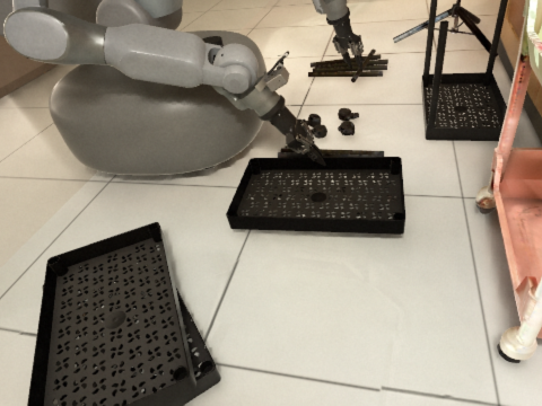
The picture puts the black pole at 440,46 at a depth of 87 centimetres.
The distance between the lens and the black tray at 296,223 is 78 centimetres.
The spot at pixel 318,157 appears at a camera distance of 90 centimetres.
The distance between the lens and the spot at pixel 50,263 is 77 centimetres.
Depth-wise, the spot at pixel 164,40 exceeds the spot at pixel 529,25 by 25 centimetres.
